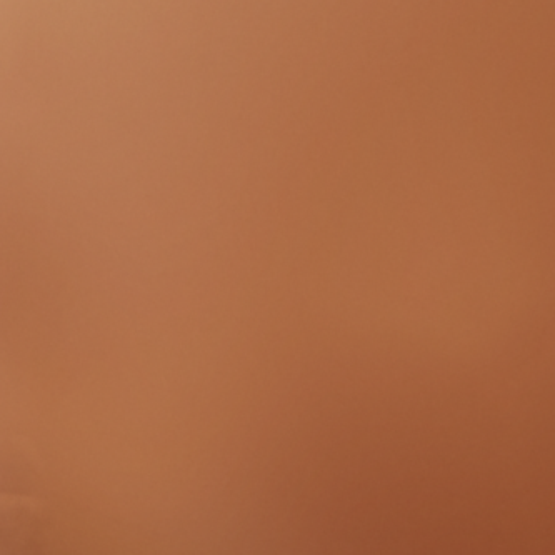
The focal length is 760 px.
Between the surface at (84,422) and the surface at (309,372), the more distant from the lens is the surface at (84,422).
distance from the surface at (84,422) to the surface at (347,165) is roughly 152 millimetres
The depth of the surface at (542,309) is 197 millimetres.
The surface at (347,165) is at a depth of 195 millimetres.
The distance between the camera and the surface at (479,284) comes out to 199 millimetres.
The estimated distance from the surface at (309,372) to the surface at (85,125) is 98 millimetres.
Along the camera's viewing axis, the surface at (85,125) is 214 millimetres out.
